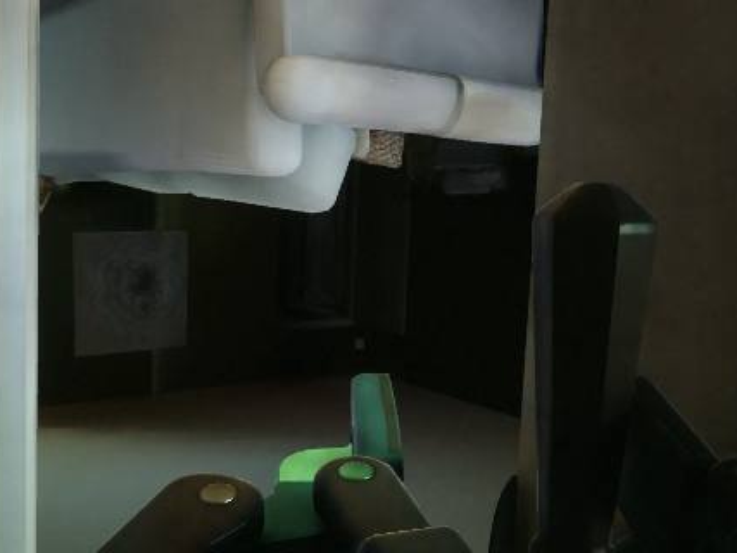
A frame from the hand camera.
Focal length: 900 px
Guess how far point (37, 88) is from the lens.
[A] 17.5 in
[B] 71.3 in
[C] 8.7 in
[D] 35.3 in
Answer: D
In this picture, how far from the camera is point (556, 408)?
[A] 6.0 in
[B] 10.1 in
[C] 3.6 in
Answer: A
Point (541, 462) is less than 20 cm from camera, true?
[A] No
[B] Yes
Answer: B
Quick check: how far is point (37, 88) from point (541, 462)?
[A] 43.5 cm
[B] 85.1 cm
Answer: B
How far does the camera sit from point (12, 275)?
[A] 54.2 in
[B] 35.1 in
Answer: B
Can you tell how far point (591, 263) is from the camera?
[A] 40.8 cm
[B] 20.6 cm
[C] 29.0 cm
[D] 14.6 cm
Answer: D
